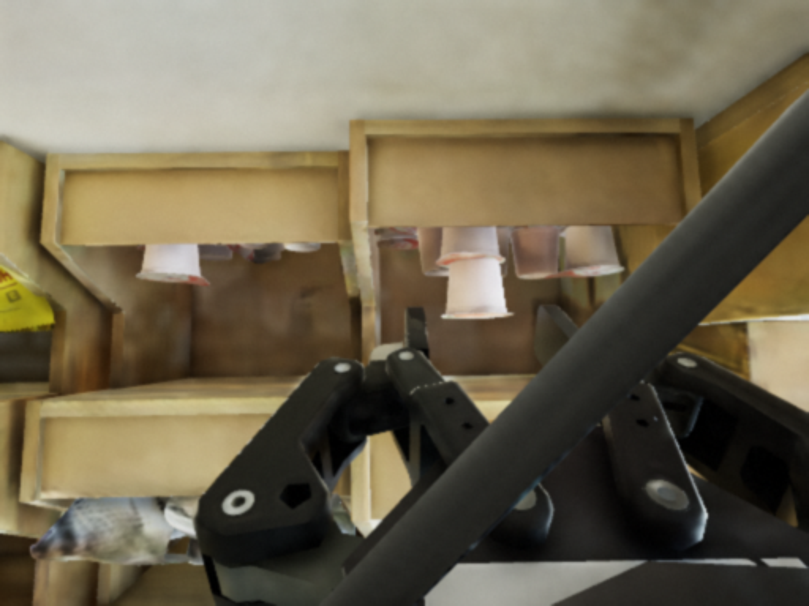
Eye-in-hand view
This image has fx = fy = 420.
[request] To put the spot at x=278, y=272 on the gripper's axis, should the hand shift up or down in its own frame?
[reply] Down.
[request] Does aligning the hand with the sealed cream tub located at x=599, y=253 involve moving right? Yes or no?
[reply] Yes.
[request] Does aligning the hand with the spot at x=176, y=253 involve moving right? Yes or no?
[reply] No.
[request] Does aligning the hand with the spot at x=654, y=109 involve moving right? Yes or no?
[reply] Yes.
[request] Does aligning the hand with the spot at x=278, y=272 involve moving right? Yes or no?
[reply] No.
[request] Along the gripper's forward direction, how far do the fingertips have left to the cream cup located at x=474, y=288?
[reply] 3.2cm.
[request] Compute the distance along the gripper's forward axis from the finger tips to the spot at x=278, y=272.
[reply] 19.9cm.
